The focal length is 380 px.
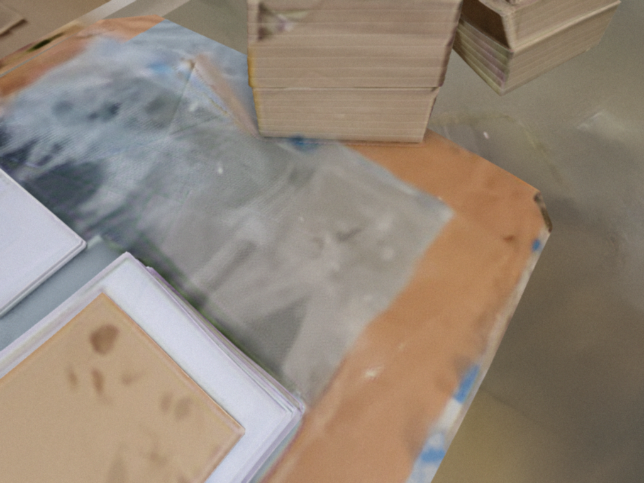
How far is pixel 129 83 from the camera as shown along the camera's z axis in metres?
0.378

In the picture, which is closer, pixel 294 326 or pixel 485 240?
pixel 294 326

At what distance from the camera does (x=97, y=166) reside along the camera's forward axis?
328 millimetres

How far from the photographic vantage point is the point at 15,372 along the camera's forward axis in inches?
8.24

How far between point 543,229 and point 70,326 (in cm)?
35.4

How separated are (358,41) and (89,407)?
0.954 ft

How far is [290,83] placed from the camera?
300 millimetres

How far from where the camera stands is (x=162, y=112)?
1.188 feet

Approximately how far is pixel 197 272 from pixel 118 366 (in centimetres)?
8.9

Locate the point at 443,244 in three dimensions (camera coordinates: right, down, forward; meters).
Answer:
(0.099, 0.003, 0.310)

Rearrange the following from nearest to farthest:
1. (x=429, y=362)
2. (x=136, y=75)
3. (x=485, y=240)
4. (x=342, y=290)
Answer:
(x=429, y=362)
(x=342, y=290)
(x=485, y=240)
(x=136, y=75)

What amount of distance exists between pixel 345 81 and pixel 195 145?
0.476 ft

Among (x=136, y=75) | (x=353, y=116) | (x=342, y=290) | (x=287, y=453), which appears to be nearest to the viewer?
(x=287, y=453)

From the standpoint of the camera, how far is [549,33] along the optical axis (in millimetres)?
387

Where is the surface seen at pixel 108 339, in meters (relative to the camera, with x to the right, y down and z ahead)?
(-0.124, 0.057, 0.221)

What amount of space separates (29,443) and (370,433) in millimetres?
186

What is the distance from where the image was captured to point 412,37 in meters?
0.282

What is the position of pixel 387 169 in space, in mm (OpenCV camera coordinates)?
(59, -65, 344)

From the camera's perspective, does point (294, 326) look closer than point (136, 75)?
Yes

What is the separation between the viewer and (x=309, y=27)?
0.886 feet

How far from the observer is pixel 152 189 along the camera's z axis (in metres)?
0.319

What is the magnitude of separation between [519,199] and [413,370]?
0.185m

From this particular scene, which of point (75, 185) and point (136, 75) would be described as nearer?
point (75, 185)
